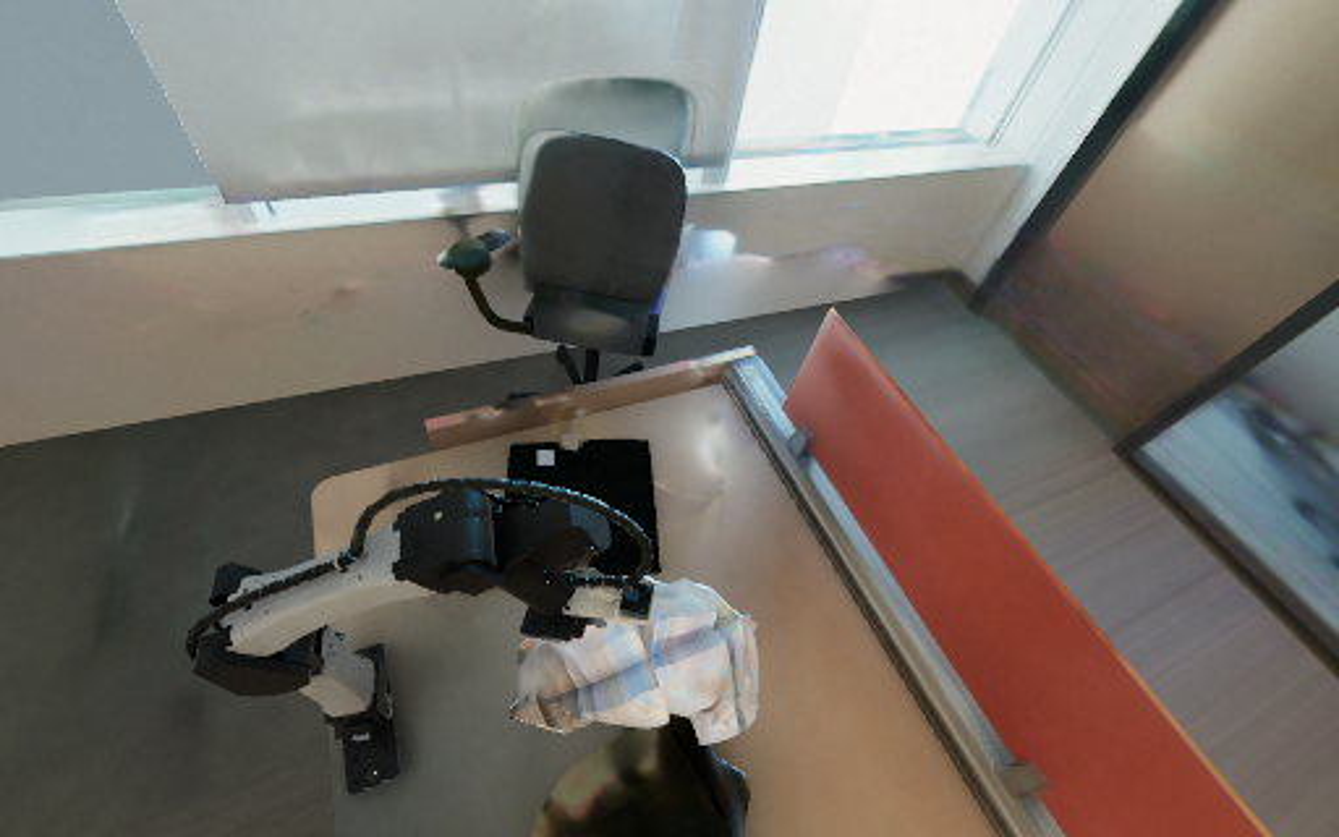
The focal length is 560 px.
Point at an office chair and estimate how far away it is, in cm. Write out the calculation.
Pixel: (571, 257)
Endpoints: (523, 334), (664, 151)
Size in pixels = sqrt((664 - 523)**2 + (334 - 151)**2) = 231 px
True size ~ 66.9 cm
Depth = focal length * true size / size in pixels = 560 * 66.9 / 231 = 162.2 cm
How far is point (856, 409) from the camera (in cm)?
103.6
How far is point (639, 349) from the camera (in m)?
1.720
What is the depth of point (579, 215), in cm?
147.1
